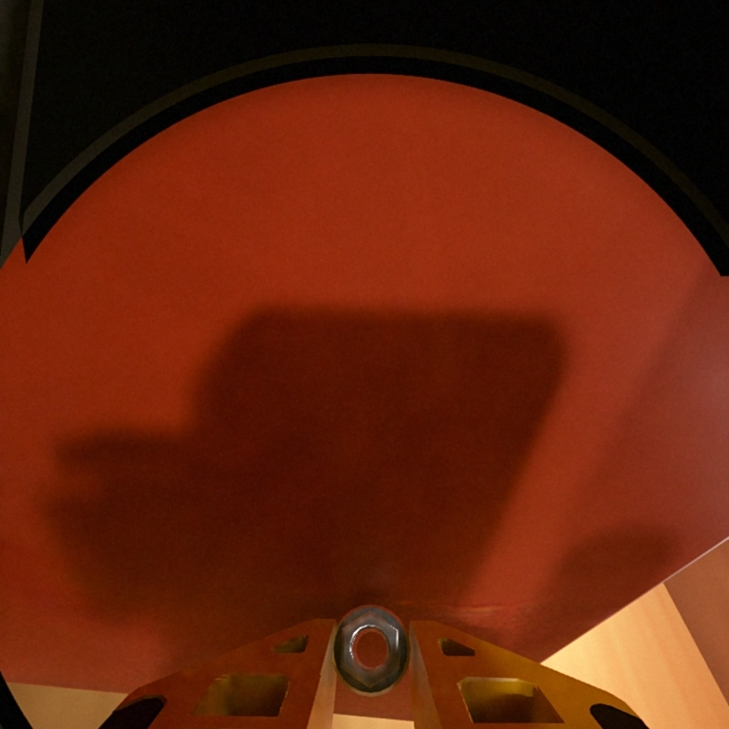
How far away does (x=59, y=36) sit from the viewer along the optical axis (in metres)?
0.015

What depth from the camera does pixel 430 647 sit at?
0.079 m

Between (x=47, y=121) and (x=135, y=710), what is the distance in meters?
0.073

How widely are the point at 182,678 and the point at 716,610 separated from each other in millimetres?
1650

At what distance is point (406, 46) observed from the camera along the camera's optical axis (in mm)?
15

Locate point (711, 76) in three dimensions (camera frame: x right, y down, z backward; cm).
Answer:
(1.1, -0.9, -1.5)

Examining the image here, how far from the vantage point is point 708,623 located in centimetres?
128.6

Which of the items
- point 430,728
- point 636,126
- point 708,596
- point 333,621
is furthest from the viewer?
point 708,596

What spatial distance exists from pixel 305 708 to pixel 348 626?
0.024 meters

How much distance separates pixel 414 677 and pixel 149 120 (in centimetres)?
9.6

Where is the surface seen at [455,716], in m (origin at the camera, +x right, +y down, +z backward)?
(0.011, 0.044, -0.061)

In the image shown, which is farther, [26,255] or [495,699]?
[495,699]

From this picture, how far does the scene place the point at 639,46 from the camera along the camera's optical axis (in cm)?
1.5

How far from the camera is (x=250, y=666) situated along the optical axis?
0.239ft

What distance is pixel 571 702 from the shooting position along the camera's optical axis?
64 mm

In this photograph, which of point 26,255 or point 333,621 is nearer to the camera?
point 26,255

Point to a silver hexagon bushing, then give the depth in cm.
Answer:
[394, 640], 8.5 cm

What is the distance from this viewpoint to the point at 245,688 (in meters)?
0.072
